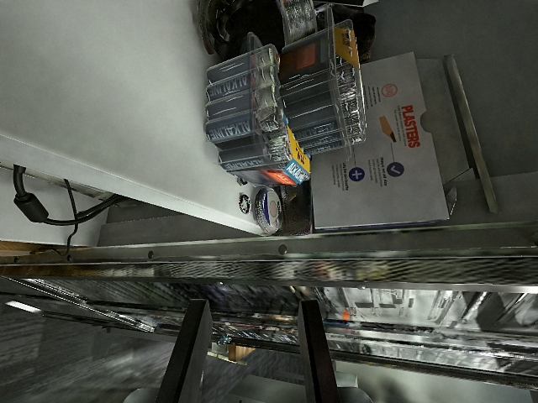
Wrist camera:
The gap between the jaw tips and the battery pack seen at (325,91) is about 11 centimeters.
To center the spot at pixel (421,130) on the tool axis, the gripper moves 13 centimeters right and 5 centimeters up.
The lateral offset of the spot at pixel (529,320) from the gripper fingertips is 25 centimeters right.
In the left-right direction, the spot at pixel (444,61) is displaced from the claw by 18 centimeters right.
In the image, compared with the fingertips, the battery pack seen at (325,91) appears higher.
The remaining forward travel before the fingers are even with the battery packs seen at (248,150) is 7 centimeters.
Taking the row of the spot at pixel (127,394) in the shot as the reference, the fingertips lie above it.
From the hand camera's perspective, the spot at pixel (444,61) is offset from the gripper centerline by 9 centimeters up.
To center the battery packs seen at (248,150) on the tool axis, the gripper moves 1 centimeter left and 5 centimeters up.
